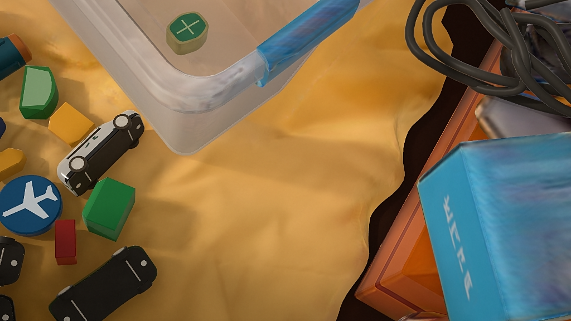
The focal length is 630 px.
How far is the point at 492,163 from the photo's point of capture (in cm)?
33.1

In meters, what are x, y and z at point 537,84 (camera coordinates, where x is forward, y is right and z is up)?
(0.385, 0.155, 0.047)

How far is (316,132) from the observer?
47.5 centimetres

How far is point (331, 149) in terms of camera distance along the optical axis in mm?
471

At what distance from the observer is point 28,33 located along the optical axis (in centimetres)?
45.6

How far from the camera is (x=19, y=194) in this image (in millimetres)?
405

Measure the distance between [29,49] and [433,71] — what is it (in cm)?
30.7

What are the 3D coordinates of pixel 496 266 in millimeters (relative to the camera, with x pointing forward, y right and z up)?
(310, 104, -52)

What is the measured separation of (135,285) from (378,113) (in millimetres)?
224

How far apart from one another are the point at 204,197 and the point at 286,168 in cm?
6.3

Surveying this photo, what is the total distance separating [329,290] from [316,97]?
0.488 feet

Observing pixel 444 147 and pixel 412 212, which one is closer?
pixel 412 212

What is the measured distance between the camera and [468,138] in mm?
407

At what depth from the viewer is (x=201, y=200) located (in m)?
0.439

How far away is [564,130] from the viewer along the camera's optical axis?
1.359ft

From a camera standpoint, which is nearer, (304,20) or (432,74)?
(304,20)

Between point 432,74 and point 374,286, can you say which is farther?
point 432,74
